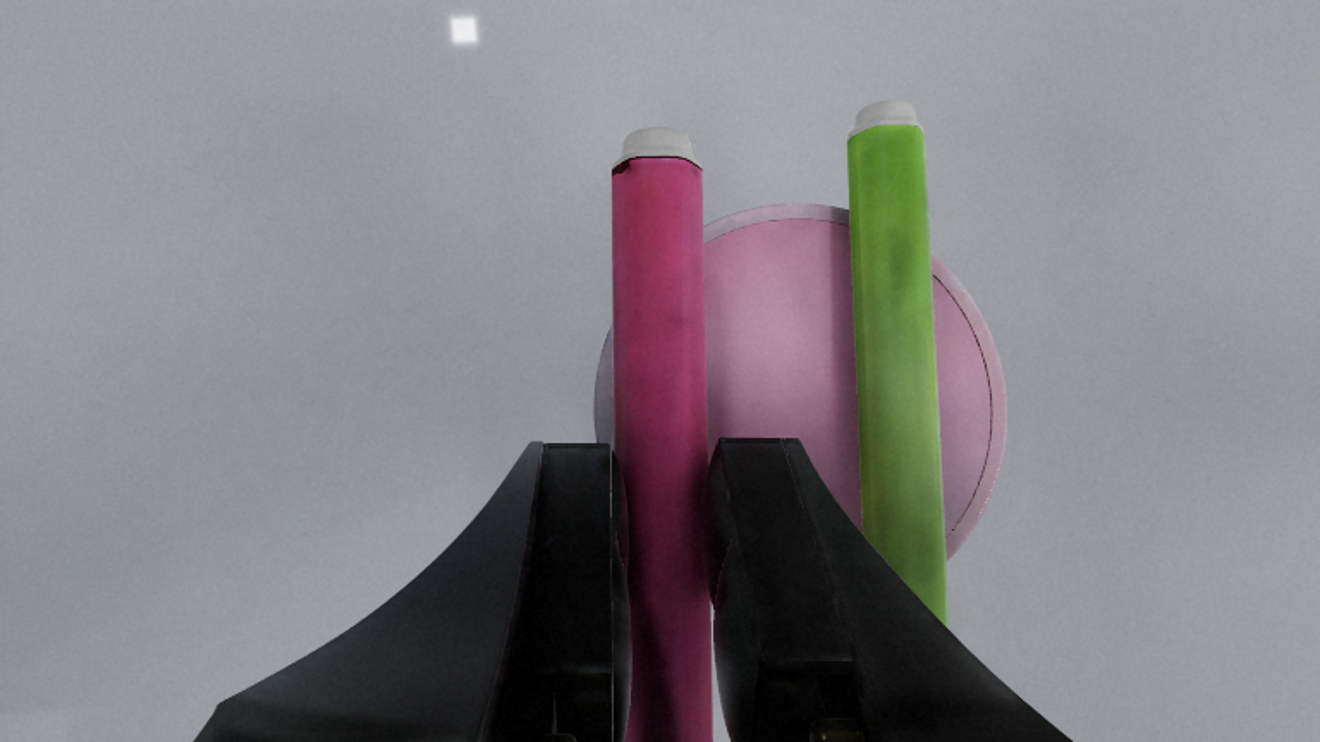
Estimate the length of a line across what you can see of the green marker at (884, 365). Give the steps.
Actual size ≈ 1.4 cm
Endpoints: (856, 367), (936, 363)
Size in the image = sqrt((936 - 856)^2 + (367 - 363)^2) = 80 px
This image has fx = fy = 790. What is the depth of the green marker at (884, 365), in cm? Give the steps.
Depth = focal length * actual size / size in the image = 790 * 1.4 / 80 = 13.8 cm
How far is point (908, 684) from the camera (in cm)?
7.5
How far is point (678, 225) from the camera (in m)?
0.119
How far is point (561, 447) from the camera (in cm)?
11.5
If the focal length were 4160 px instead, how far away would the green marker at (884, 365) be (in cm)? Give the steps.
Depth = focal length * actual size / size in the image = 4160 * 1.4 / 80 = 72.8 cm
